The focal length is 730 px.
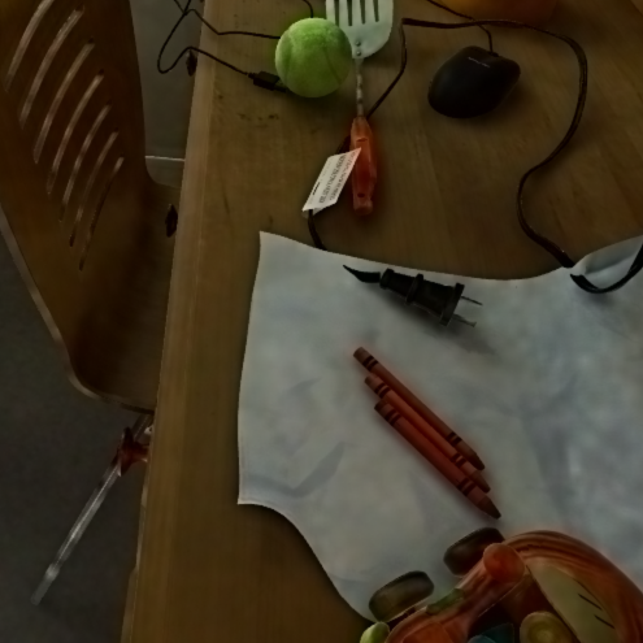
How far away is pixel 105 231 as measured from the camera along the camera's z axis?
83.6 cm

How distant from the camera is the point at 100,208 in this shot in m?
0.819

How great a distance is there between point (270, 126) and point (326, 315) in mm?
202

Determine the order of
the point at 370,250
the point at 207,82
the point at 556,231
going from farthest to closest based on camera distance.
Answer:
the point at 207,82 → the point at 556,231 → the point at 370,250

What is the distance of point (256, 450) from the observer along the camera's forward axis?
0.381 metres

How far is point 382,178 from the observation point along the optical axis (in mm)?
561

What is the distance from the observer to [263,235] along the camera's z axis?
0.477 meters

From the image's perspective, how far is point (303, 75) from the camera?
0.577 metres

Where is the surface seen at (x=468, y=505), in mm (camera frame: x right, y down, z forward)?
(71, 91, 395)

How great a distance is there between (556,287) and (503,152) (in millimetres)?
166

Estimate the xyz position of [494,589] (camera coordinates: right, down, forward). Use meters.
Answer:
(0.065, 0.103, 0.312)

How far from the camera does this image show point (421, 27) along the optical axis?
731 millimetres

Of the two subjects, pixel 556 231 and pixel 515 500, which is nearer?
pixel 515 500

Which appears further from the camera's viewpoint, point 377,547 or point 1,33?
point 1,33

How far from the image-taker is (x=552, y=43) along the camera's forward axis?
2.460ft

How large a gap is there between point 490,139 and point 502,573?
40.2cm

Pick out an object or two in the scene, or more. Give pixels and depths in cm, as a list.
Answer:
- black computer mouse (481,91): 62.4 cm
- red-orange crayon (463,479): 39.4 cm
- wooden chair (25,107): 62.0 cm
- yellow tennis ball (299,52): 56.9 cm

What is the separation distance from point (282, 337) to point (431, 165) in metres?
0.223
